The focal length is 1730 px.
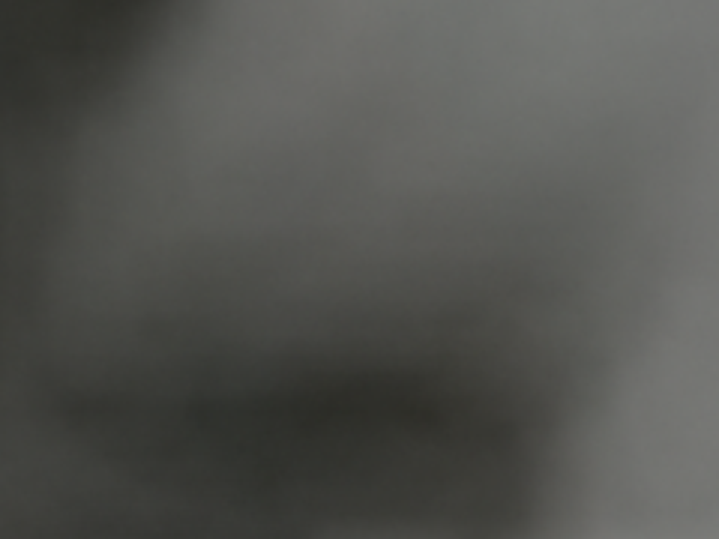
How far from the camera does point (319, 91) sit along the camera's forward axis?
0.108m

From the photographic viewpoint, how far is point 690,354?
12.6 cm

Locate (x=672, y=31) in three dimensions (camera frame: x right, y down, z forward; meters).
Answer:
(0.019, -0.015, 0.109)

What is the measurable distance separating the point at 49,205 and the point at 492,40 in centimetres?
3.0

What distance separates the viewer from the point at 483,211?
0.379 ft

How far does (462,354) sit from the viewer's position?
0.404 ft

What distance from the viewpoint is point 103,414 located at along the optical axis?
0.122 metres

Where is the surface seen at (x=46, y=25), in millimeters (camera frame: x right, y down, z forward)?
(-19, -14, 103)

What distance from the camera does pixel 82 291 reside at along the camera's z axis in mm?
115

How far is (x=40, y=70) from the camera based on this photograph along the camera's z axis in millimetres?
104

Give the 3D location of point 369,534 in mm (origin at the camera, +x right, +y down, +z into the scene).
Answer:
(1, 20, 133)

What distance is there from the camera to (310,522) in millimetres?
132

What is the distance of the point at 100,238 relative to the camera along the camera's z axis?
11.3cm

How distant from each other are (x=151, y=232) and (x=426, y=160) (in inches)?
0.73
